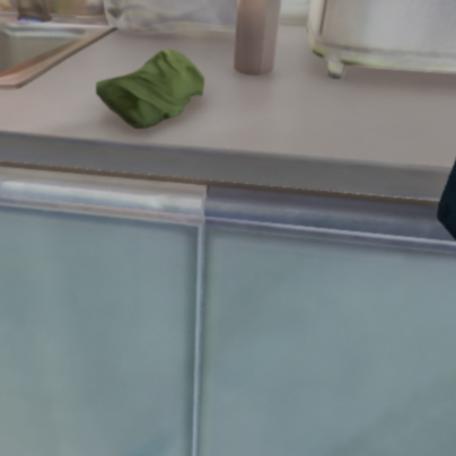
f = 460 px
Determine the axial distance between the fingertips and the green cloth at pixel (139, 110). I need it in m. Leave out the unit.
0.26
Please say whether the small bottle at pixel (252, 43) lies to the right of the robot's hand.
yes
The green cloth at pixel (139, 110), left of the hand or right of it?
left
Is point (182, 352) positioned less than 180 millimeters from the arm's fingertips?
no
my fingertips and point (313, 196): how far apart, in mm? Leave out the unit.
284
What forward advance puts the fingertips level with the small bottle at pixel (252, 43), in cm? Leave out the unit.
42
